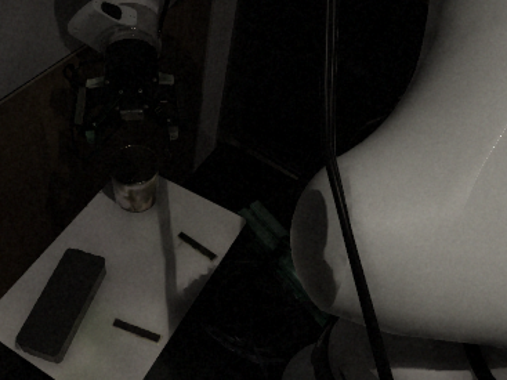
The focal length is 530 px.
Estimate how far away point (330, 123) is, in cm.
29.0
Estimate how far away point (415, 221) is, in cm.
27.0
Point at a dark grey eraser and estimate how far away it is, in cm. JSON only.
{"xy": [55, 307], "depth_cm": 59.4}
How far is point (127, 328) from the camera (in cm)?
60.8
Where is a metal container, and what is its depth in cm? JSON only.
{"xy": [127, 166], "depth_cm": 72.2}
